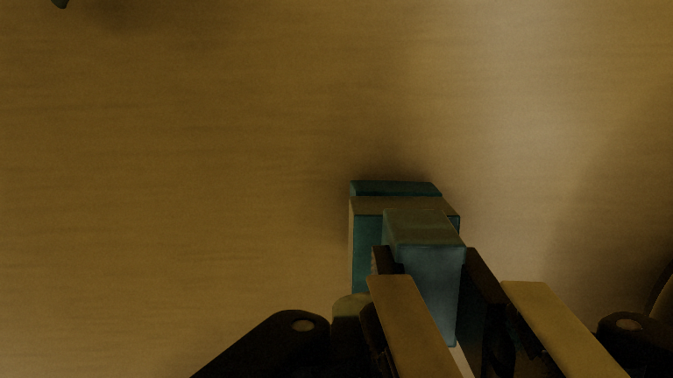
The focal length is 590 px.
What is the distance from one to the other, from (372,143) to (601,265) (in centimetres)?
11.8

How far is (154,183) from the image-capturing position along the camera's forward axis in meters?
0.25

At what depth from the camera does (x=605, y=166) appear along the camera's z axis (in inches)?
9.95

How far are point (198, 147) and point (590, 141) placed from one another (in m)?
0.17

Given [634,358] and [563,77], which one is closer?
[634,358]

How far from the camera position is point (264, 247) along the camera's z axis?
0.26 m

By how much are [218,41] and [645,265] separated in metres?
0.21

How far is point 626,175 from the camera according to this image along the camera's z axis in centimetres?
25.4

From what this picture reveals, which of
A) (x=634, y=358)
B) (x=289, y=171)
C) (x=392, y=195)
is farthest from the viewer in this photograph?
(x=289, y=171)

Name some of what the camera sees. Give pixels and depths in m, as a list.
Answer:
- teal block (429, 188): 0.237 m

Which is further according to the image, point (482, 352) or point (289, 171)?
point (289, 171)

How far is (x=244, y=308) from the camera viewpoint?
10.52 inches

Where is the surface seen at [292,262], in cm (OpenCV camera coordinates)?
(-2.0, 3.3, 26.2)

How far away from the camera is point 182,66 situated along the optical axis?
23.9cm

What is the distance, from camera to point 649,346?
0.12m

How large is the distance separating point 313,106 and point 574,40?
110mm

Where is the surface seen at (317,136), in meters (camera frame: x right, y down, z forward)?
(-0.008, -0.022, 0.247)

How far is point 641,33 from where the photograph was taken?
0.24 meters
